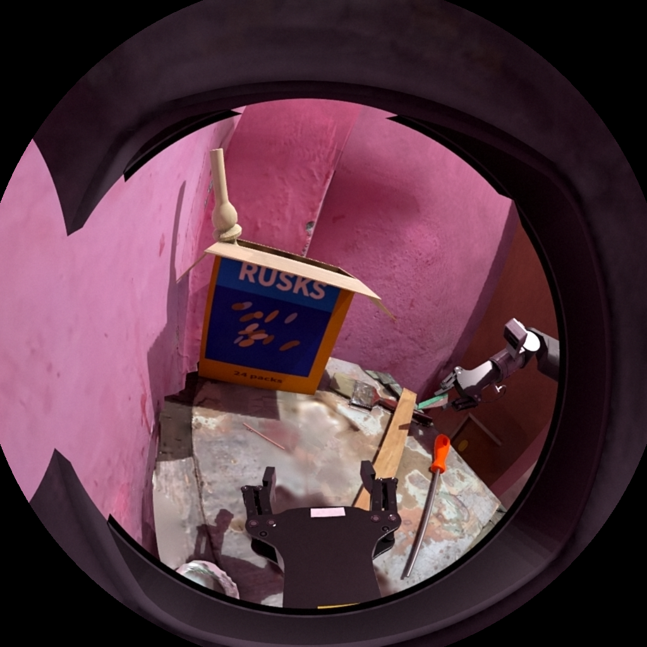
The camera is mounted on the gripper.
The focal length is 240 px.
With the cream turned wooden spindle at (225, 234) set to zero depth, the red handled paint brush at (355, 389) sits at 0.200 m.
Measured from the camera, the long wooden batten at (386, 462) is 0.310 m away.
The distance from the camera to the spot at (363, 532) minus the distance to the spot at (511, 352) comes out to -0.275 m.
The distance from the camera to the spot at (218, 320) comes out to 0.339 m.
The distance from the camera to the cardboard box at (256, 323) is 0.355 m.
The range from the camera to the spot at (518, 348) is 0.314 m.
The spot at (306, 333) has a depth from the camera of 0.381 m.
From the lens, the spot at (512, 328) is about 0.312 m away.
